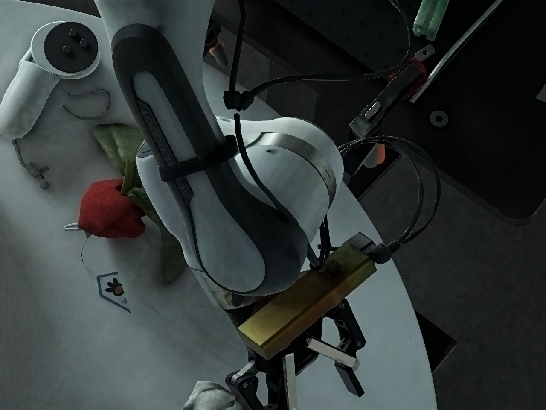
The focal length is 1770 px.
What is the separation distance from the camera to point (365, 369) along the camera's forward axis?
1824mm

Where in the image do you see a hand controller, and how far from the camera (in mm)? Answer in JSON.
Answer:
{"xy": [64, 49], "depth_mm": 1895}

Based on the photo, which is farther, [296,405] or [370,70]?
[370,70]

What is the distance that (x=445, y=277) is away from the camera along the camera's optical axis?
8.758 feet

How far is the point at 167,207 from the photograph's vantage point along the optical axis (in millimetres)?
1598

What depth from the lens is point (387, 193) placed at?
271.5 cm

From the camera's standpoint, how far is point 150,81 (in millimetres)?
1448

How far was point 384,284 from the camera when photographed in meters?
1.86

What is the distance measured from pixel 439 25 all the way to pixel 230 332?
393 millimetres

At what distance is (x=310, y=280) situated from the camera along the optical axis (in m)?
1.62

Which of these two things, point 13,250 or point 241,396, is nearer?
point 241,396

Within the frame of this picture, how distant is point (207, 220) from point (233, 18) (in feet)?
1.54

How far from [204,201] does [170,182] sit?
1.32 inches

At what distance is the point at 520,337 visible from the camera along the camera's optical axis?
264.2cm

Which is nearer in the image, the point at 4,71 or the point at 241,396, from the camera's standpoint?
the point at 241,396

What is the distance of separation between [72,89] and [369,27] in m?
0.33

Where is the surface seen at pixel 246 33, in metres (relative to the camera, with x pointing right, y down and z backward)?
(-0.029, -0.183, -1.899)

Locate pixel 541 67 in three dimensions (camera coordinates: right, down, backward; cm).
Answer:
(28.9, -14.8, -190.9)
